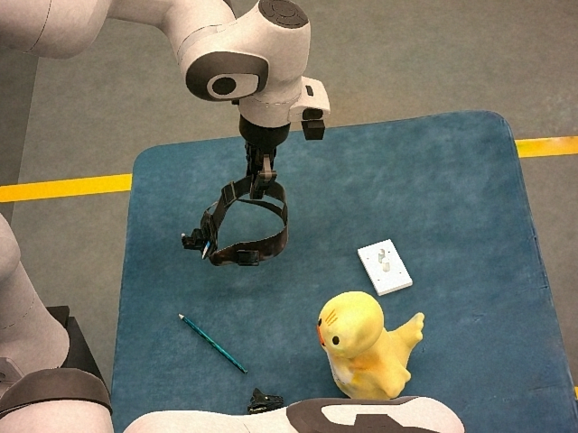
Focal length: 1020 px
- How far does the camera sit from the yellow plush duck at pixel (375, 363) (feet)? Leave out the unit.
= 4.9
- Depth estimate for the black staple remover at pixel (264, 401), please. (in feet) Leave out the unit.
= 5.1
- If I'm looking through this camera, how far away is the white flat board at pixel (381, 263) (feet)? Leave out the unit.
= 5.7
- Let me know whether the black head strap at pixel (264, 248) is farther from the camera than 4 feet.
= Yes.
